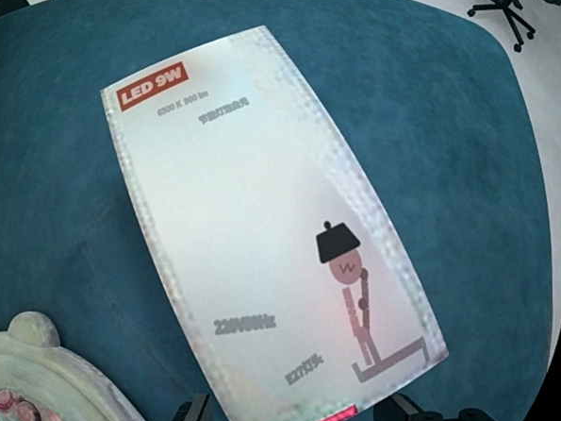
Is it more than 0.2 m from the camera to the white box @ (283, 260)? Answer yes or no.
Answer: no
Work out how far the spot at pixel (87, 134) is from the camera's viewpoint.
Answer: 0.234 m
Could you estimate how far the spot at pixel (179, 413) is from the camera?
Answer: 0.110 m
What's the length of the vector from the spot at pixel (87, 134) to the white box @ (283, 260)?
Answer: 0.225 m
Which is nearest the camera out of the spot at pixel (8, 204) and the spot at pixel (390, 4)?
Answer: the spot at pixel (8, 204)
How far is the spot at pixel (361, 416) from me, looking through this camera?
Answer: 0.189 m
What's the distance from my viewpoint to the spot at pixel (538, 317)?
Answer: 0.216 m
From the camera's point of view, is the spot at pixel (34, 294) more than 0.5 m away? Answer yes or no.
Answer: no
